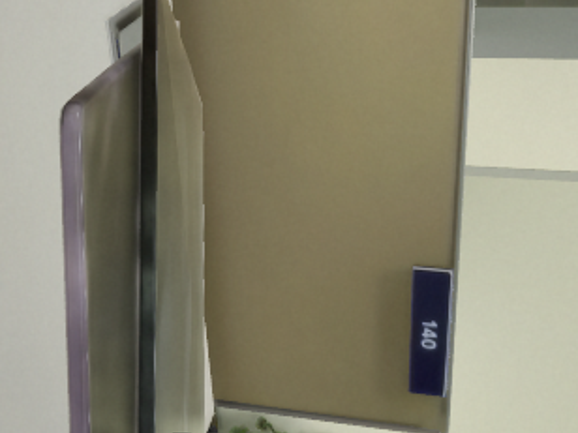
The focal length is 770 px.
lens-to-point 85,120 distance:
6.7 cm
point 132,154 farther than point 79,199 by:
3.1 cm
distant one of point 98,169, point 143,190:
point 143,190
